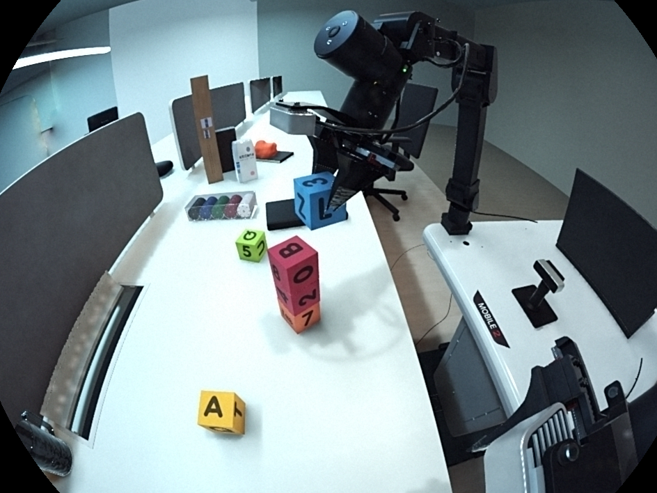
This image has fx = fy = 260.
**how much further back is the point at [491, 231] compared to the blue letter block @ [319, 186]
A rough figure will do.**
34 centimeters.

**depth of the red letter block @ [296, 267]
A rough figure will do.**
32 centimeters.

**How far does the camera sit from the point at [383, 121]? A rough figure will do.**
26 centimeters.

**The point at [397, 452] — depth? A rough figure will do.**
25 centimeters.

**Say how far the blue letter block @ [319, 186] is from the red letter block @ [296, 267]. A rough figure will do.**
10 centimeters.

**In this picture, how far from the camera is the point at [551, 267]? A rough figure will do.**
35 centimeters.

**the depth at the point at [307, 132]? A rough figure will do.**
22 centimeters.

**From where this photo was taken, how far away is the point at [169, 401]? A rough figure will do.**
29 centimeters.

